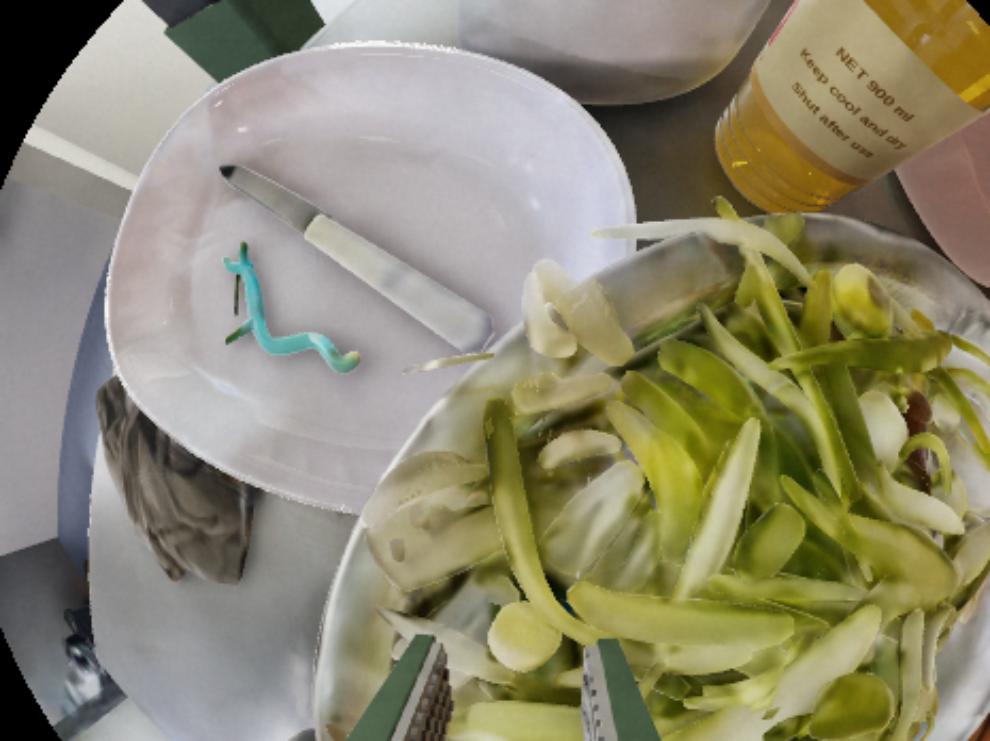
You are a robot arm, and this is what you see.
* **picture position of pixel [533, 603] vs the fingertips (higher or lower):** higher
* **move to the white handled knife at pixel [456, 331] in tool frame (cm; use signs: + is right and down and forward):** -3.5, -9.4, 11.1
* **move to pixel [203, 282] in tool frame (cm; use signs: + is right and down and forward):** -22.1, -14.2, 12.2
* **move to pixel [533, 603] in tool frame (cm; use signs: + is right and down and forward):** 0.4, -1.2, 1.9
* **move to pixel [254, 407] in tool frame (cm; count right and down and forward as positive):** -15.3, -5.9, 10.8
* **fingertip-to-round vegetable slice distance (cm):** 1.5
